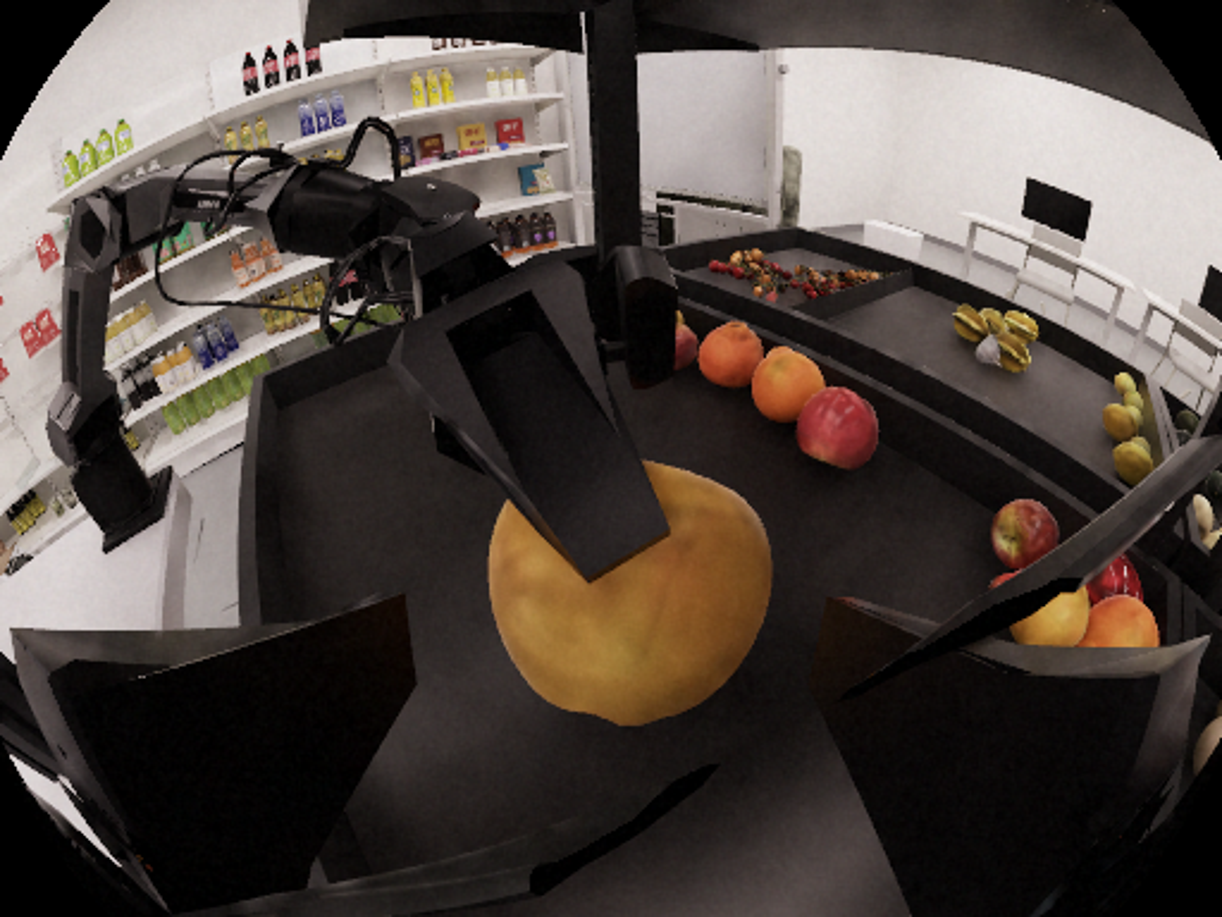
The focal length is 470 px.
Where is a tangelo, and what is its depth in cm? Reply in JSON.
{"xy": [743, 349], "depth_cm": 60.9}
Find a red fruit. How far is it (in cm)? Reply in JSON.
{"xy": [1020, 536], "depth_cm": 33.6}
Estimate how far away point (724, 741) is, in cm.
28.8
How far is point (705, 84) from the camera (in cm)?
119.6
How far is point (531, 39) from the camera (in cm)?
59.2
